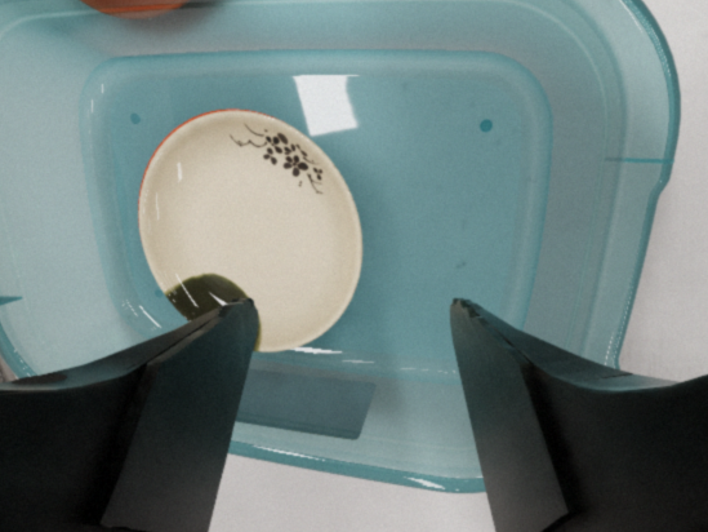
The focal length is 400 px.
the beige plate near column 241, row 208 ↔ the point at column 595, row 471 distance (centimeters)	24
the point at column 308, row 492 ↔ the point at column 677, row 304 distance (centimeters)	31
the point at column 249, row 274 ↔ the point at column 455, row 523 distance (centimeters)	25
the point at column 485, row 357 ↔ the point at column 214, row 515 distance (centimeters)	39
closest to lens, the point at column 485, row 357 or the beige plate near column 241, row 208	point at column 485, row 357
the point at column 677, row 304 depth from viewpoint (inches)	9
